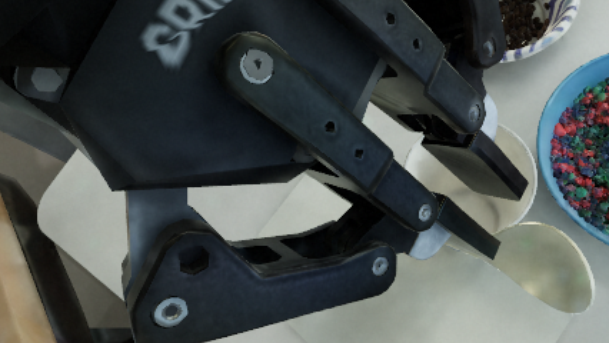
From the camera, the spot at (472, 340) is more distant than the spot at (47, 72) by 22.5 cm.
In this photo, of the spot at (523, 233) and the spot at (235, 323), the one closer to the camera is the spot at (235, 323).
The spot at (189, 152) sits 7.5 cm from the camera.
Out of the spot at (92, 235) and the spot at (592, 330), closest to the camera is the spot at (592, 330).
As the crow flies, the spot at (189, 152) to the spot at (235, 323) is 3.5 cm.
